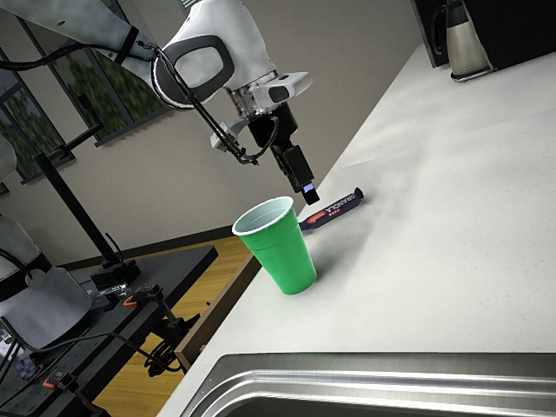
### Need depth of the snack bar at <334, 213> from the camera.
71.6 cm

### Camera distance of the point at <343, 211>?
71.8 cm

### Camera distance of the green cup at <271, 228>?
51.4 cm

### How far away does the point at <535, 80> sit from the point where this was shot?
87.2 cm

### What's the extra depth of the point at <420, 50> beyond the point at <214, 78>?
131.8 cm

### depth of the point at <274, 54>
240.2 cm

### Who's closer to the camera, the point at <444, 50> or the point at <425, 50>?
the point at <444, 50>

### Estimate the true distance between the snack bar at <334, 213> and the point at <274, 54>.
192.3 cm

